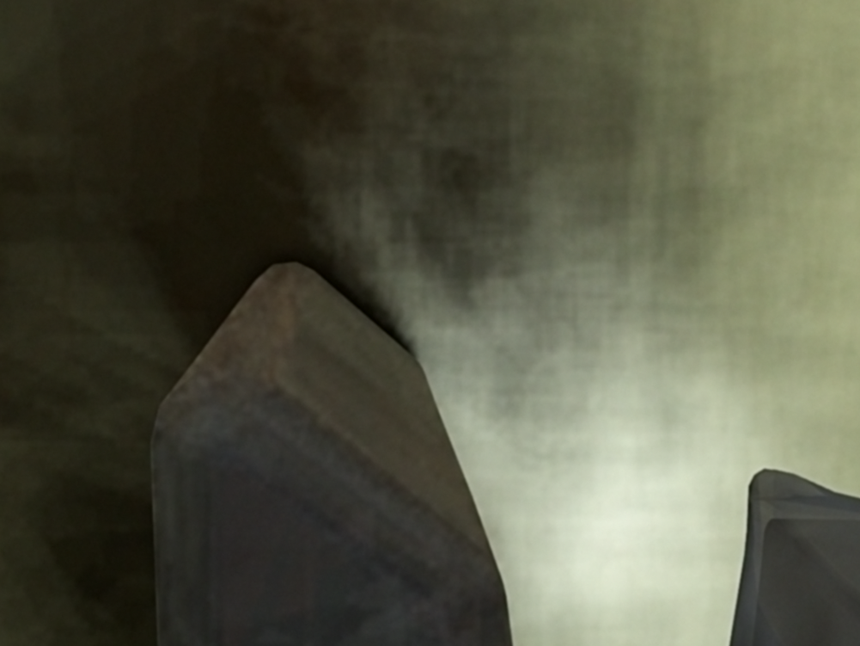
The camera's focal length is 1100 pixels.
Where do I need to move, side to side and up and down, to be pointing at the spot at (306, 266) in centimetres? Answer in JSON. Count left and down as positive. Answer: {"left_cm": 1.1, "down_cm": -2.3}
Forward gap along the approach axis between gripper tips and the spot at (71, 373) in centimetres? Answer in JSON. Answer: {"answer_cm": 6.1}
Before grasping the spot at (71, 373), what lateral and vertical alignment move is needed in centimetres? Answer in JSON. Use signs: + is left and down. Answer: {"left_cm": 4.3, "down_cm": -0.8}
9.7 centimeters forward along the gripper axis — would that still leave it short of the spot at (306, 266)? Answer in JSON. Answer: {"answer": false}
